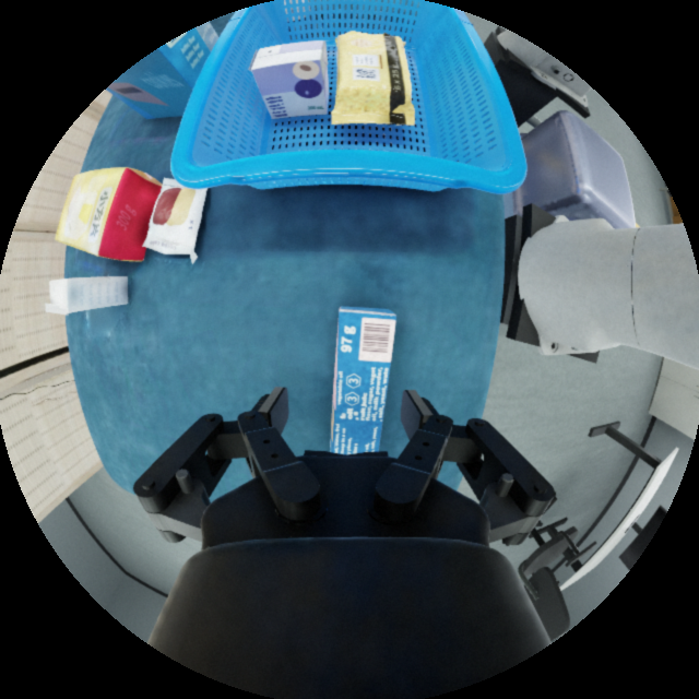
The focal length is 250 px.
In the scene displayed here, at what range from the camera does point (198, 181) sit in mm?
116

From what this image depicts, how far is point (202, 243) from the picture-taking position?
22.3 cm

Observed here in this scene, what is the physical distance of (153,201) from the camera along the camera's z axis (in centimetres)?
19.3

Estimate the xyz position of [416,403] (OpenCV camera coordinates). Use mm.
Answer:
(36, 29, 126)

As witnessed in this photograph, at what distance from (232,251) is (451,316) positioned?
0.24 meters

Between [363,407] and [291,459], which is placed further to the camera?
[363,407]

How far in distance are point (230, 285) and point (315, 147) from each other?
175 millimetres

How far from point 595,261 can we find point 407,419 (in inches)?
8.29

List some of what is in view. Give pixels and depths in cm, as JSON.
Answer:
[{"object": "blue basket", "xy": [505, 170], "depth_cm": 11.6}, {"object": "long blue snack box", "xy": [377, 334], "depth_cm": 20.4}, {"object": "white drink carton", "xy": [110, 294], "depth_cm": 19.7}, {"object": "white snack packet", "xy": [181, 233], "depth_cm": 19.9}, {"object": "yellow snack pack", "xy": [369, 94], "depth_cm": 13.9}]

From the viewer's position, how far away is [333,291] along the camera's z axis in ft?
0.79

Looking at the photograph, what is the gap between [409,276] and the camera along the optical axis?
0.778 feet

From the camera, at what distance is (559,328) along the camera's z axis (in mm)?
194

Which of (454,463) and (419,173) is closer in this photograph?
(419,173)

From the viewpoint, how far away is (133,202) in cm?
16.5

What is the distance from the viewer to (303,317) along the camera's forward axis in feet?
0.80

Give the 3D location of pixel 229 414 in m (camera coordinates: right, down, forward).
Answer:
(-0.146, 0.079, 0.269)

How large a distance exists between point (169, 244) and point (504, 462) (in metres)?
0.33

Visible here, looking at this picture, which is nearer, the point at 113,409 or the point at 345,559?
the point at 345,559
